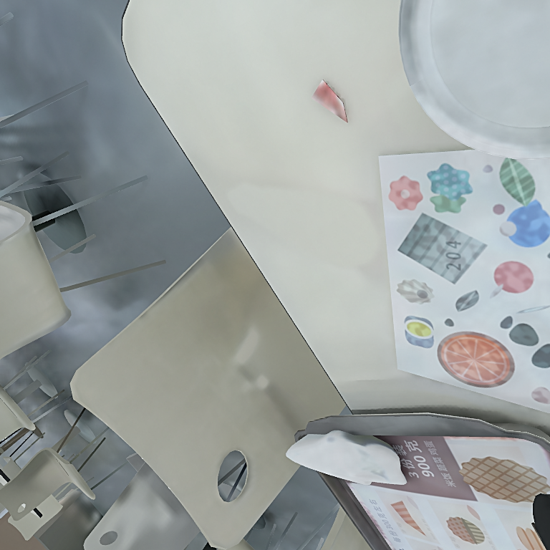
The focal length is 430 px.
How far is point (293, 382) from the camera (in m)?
0.767
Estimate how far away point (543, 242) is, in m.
0.273
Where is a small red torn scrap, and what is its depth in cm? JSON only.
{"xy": [329, 96], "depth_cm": 29.6}
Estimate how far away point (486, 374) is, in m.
0.350
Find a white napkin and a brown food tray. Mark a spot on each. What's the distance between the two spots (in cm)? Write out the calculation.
White napkin: pixel (372, 460), depth ≈ 44.9 cm
Brown food tray: pixel (382, 427), depth ≈ 42.4 cm
Gap in the image plane ≈ 4.4 cm
Depth gap = 44.9 - 42.4 = 2.5 cm
Straight-line distance = √(gap in the image plane² + depth gap²) = √(4.4² + 2.5²) = 5.1 cm
